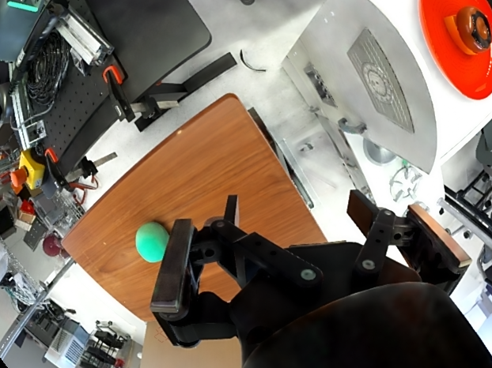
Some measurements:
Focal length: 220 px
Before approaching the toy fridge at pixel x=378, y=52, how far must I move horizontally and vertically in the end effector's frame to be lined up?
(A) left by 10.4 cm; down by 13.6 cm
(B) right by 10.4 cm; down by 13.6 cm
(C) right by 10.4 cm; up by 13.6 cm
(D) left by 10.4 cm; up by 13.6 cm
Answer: (C)
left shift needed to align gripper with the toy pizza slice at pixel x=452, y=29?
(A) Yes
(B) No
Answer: (B)
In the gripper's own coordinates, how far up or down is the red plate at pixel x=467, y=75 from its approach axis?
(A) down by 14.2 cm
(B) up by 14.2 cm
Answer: (B)
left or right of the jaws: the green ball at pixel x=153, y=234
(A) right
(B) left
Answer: (B)
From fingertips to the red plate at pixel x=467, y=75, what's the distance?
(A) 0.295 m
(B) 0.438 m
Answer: (A)
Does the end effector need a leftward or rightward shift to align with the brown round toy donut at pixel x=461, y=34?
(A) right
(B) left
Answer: (A)
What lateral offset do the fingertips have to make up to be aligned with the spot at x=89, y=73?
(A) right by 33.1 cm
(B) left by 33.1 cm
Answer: (B)
